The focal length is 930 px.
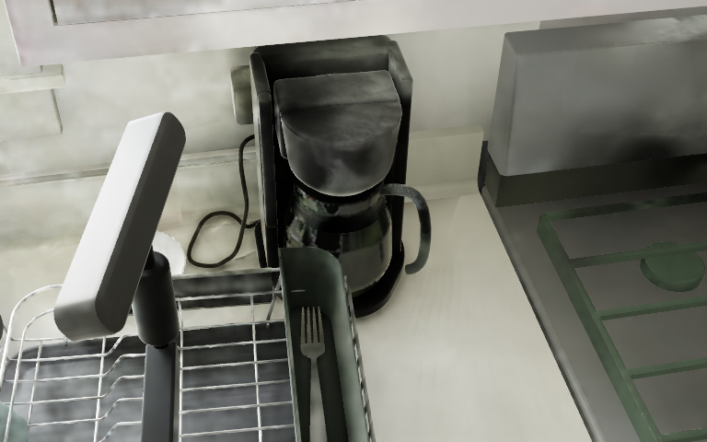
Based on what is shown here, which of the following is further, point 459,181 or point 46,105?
point 459,181

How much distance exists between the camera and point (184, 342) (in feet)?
3.69

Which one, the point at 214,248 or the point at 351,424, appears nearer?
the point at 351,424

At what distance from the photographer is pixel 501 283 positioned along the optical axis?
4.085 feet

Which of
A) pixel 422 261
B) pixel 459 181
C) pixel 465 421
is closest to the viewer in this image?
pixel 465 421

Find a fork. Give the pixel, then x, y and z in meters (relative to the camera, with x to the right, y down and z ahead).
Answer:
(315,432), at (-0.041, 0.226, 0.998)

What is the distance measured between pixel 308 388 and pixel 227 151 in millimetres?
388

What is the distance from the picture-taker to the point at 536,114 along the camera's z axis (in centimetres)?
122.3

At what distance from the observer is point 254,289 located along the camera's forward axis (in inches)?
43.92

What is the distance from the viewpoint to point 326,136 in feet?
3.23

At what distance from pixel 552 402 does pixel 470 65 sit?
46.2cm

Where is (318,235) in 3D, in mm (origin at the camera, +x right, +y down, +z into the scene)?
(-42, 17, 1102)

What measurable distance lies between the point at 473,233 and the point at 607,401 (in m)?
0.32

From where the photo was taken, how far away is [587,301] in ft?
3.82

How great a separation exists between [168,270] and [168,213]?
0.70 metres

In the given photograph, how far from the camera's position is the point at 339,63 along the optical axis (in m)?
1.09

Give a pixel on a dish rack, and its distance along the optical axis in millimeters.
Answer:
(233, 283), 1103 millimeters

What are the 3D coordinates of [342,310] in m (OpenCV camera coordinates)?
(-0.012, 0.099, 1.026)

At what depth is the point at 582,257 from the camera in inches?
48.08
